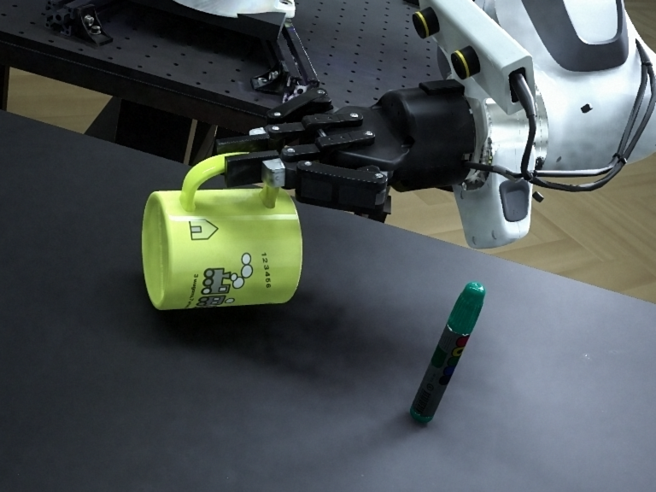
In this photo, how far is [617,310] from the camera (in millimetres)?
839

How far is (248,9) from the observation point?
97.3 cm

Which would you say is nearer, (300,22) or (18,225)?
(18,225)

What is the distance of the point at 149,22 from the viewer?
1.010 meters

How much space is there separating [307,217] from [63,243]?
0.745 feet

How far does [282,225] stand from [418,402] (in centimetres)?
15.6

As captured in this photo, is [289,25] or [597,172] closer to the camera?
[597,172]

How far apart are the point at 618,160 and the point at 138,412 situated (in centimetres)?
36.8

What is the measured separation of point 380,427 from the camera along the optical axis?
627 mm

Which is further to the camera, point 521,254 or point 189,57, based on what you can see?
point 521,254

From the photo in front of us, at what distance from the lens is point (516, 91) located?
1.833 ft

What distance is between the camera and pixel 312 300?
0.728 m

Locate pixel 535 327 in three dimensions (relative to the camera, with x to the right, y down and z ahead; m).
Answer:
(0.177, 0.070, 0.780)

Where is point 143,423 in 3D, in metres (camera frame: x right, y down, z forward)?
(-0.116, 0.112, 0.573)

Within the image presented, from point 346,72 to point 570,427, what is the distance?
20.38 inches

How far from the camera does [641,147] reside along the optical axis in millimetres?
688

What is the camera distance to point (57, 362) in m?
0.598

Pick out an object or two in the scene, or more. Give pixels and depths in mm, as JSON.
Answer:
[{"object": "marker", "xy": [429, 401], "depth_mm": 627}, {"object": "yellow-green mug", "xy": [201, 248], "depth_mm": 616}]
